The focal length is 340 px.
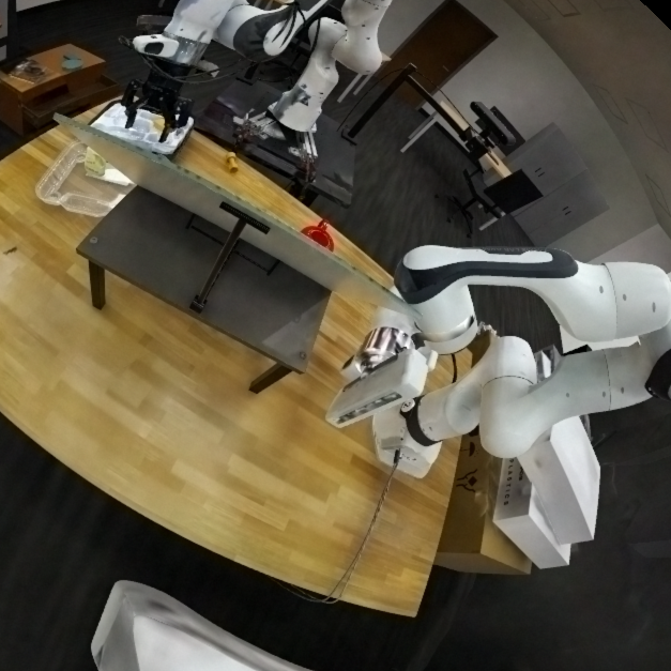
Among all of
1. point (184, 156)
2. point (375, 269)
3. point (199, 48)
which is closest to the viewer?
point (199, 48)

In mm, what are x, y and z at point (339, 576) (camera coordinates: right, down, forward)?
(17, 507, 585)

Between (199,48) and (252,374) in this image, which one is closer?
(199,48)

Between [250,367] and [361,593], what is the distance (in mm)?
564

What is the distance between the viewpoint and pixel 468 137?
95.9 cm

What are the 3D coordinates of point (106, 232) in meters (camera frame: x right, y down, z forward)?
(-0.333, -0.160, 0.401)

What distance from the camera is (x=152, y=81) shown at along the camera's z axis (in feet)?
1.364

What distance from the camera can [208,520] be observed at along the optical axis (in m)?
0.499

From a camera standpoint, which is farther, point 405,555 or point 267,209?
point 267,209

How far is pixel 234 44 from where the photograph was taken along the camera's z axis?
0.413m

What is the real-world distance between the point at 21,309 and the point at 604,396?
3.399 feet

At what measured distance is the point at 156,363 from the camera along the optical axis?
0.561m

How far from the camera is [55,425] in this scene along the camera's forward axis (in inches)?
16.09

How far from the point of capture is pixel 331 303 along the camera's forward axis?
872 millimetres

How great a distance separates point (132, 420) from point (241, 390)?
0.223 metres

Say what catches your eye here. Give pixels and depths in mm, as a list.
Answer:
- dark stand (239, 296): 493 mm
- whiteboard easel (237, 209): 275 mm

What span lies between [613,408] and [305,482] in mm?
608

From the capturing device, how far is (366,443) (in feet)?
2.499
